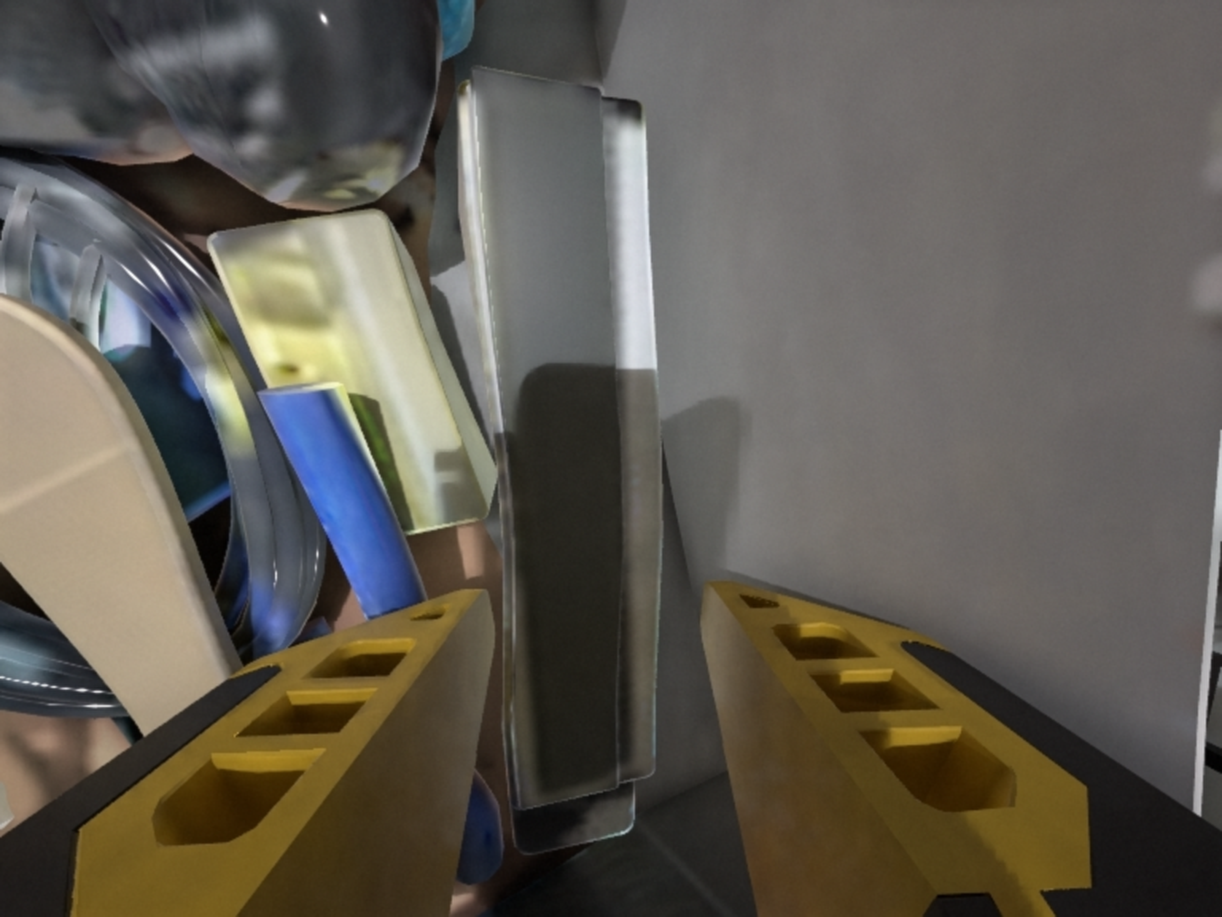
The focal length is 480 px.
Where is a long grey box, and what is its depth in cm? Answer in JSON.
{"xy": [538, 196], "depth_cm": 7.4}
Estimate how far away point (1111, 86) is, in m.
0.038
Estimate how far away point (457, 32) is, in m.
0.099
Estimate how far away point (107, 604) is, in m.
0.076
